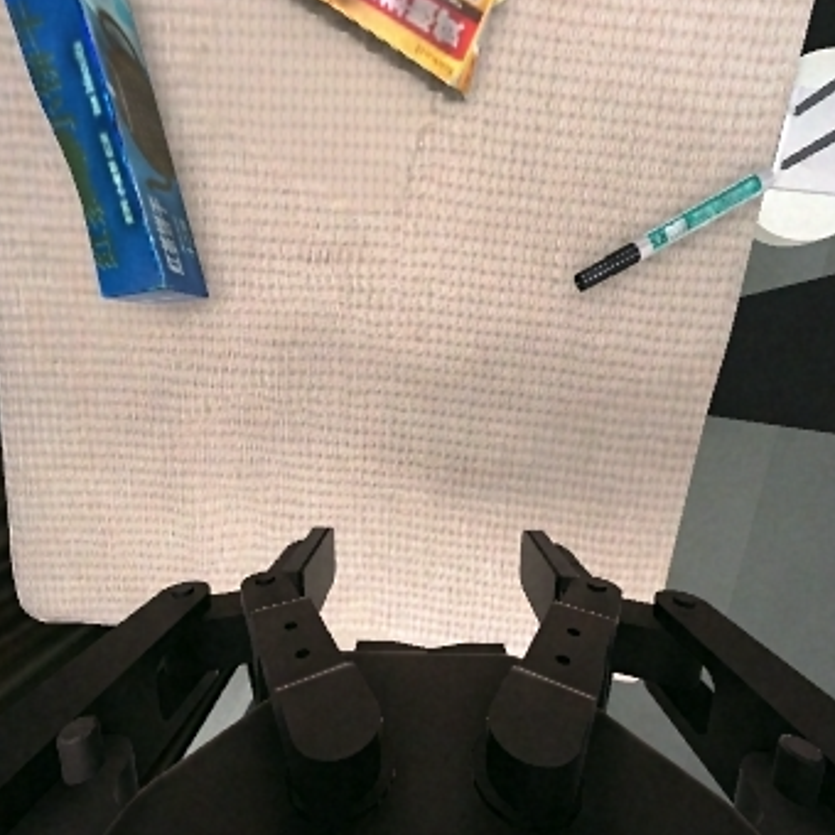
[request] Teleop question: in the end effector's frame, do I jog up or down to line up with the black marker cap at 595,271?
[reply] Up
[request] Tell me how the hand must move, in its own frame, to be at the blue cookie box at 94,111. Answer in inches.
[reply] Left 8.2 inches, up 9.0 inches, forward 5.4 inches
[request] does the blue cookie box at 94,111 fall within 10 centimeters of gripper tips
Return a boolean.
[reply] False
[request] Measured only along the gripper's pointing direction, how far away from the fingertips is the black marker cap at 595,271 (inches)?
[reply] 7.0 inches
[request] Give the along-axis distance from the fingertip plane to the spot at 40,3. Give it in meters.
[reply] 0.135 meters
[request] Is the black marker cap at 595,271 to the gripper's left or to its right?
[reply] Right
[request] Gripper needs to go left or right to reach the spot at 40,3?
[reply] Left
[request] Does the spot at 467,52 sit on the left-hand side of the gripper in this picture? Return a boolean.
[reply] False
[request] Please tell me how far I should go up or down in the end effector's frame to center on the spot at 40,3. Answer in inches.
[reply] Up 11.1 inches
